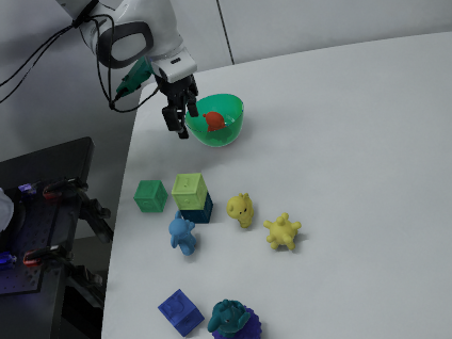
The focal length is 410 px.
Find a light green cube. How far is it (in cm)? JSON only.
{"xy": [187, 197], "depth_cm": 81.2}
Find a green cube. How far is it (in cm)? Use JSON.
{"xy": [157, 194], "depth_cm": 89.5}
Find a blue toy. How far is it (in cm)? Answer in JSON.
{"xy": [184, 235], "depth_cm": 78.6}
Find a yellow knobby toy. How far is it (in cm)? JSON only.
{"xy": [281, 226], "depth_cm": 77.8}
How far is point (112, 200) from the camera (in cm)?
171.0
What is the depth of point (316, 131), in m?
1.025
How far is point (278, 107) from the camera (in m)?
1.116
